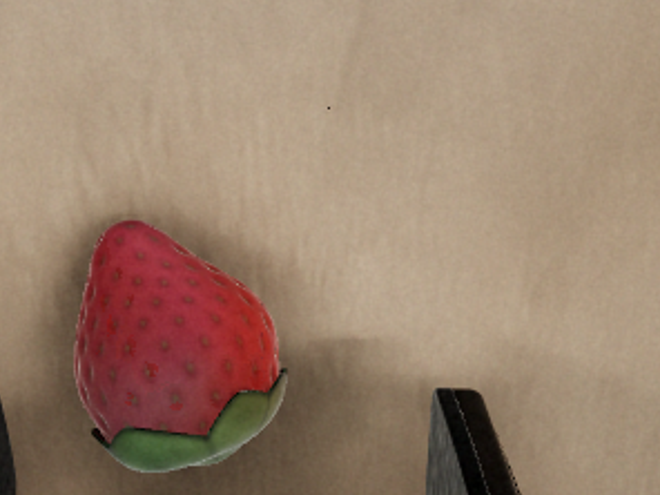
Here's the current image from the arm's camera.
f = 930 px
Prompt: What gripper opening do I need for the strawberry? [centimetres] Just the number.
Response: 3.3

Prompt: What's the depth of the strawberry in this frame? [centimetres] Just the number.
Response: 12.8

